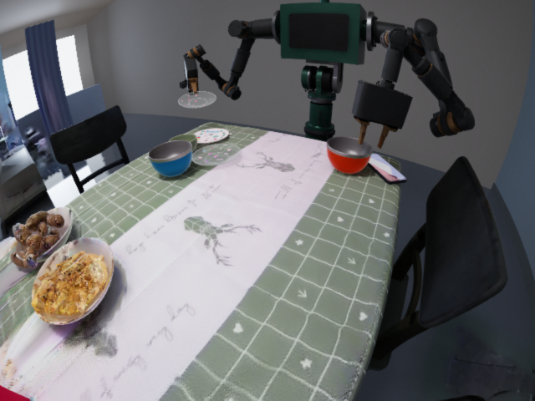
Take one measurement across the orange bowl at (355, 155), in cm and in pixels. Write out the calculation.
Actual span ≈ 11.1 cm
Edge pixels: (326, 149), (369, 160)
Span in pixels = √((369 − 326)² + (160 − 149)²) = 44 px
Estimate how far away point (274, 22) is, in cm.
76.6
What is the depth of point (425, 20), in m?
0.51
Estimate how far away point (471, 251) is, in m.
0.27
